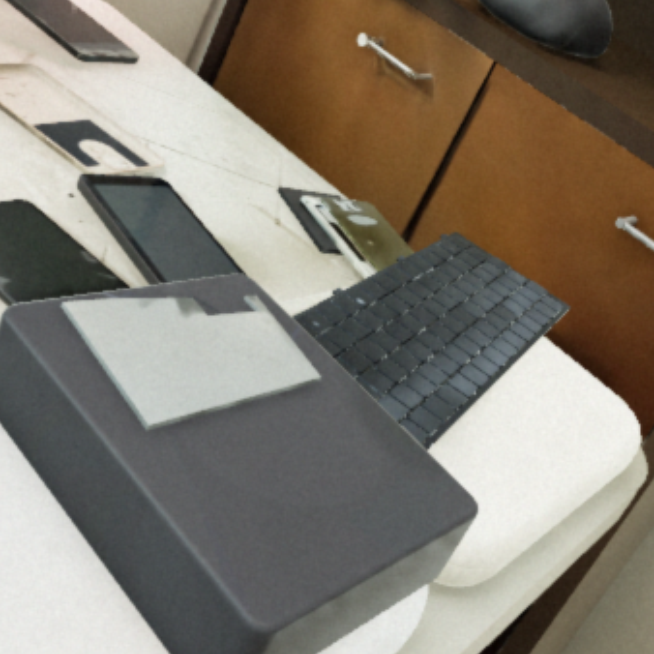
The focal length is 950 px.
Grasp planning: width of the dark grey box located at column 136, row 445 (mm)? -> 144mm
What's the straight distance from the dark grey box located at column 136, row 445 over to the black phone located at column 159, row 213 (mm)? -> 338mm
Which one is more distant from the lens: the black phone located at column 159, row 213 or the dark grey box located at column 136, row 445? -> The black phone
